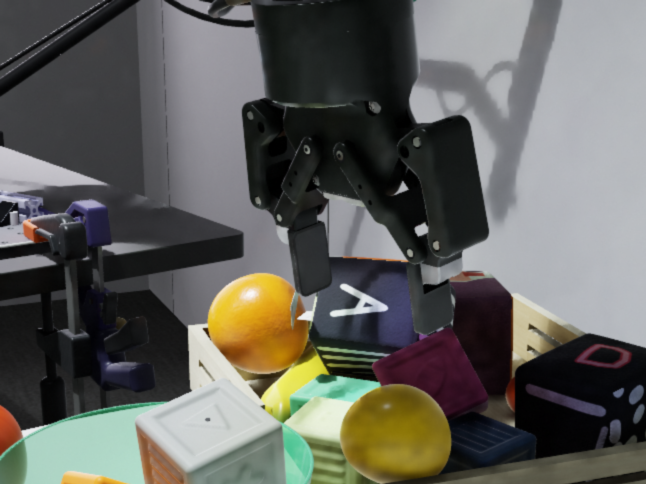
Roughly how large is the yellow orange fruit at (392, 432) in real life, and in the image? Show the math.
True size ≈ 5.9 cm
Edges: (340, 441), (448, 424)
Size in the image = √((448 − 340)² + (441 − 424)²) = 109 px
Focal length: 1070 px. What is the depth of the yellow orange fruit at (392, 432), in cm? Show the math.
Distance from the camera = focal length × true size ÷ size in the image = 1070 × 5.9 ÷ 109 = 57.9 cm
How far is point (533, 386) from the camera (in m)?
0.656
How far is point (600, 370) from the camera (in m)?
0.647
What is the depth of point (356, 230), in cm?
204.2
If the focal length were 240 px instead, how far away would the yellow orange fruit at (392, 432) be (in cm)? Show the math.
Distance from the camera = focal length × true size ÷ size in the image = 240 × 5.9 ÷ 109 = 13.0 cm
